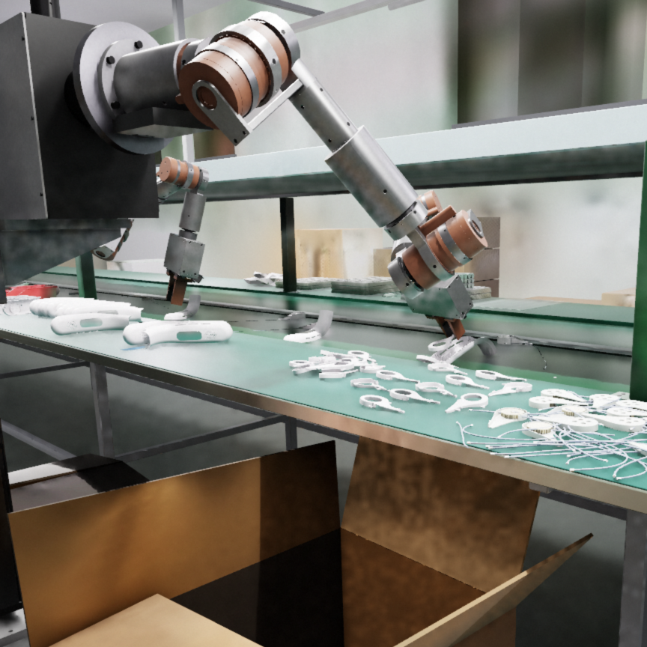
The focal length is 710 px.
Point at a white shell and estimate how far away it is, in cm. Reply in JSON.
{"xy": [222, 331], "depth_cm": 174.1}
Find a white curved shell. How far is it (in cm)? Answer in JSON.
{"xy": [98, 323], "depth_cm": 196.4}
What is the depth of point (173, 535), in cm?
112.1
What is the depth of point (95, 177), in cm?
107.4
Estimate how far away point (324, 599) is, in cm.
137.5
